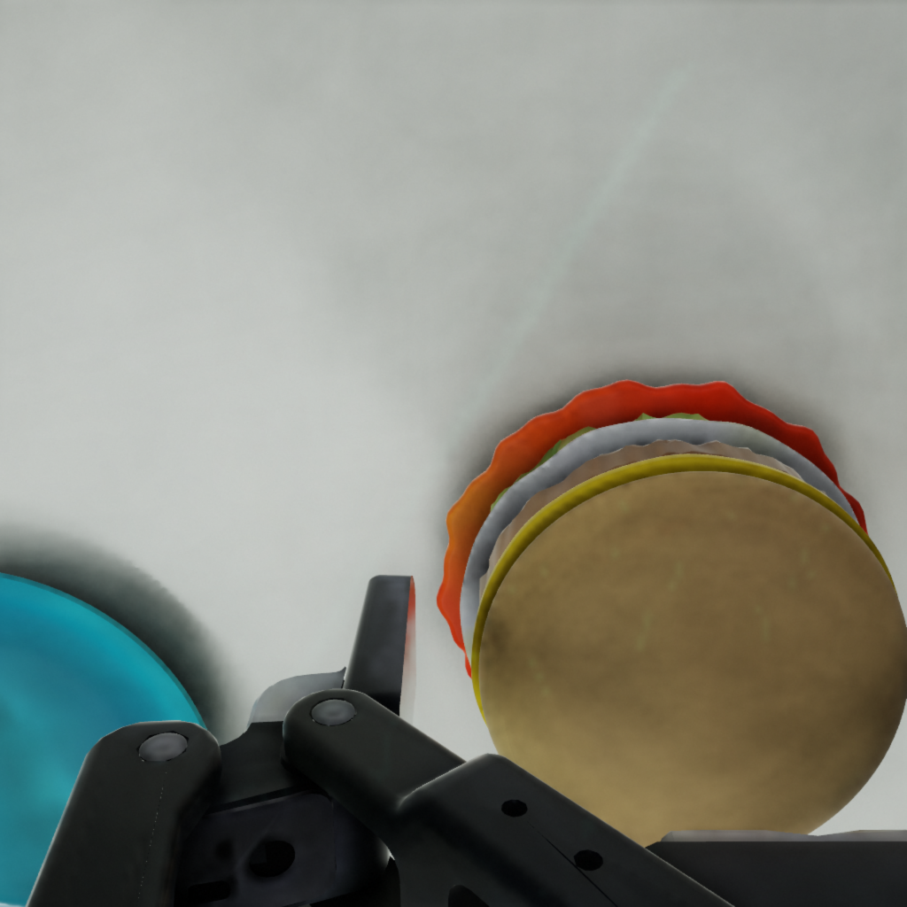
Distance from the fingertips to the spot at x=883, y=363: 2.5 inches.
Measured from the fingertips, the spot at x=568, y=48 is 3.8 inches away.
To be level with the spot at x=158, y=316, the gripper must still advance 1.1 inches.
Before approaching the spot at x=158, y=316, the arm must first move 3.6 inches left and 1.7 inches up.
